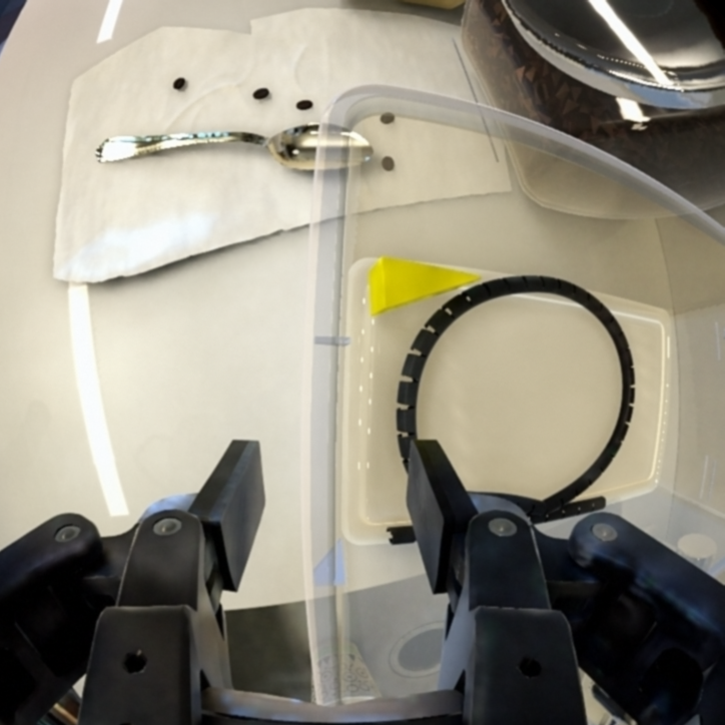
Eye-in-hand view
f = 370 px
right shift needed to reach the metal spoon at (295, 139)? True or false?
false

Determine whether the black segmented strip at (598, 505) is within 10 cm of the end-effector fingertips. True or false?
false

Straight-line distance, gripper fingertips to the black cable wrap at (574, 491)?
Measured from the fingertips, the black cable wrap at (574, 491) is 19.3 cm away.

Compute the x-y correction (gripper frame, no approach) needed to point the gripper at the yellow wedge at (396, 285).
Aligning the claw with the yellow wedge at (396, 285) in the tool frame takes 2.6 cm right and 4.9 cm up.

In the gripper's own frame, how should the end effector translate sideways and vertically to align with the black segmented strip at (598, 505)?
To line the gripper up with the black segmented strip at (598, 505) in its own frame, it should move 18.6 cm right and 9.0 cm down.

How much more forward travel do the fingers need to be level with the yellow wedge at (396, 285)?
The fingertips would draw even with the yellow wedge at (396, 285) after a forward move of 7.2 cm.

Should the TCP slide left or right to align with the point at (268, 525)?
Compared with the jaws, the point at (268, 525) is off to the left.

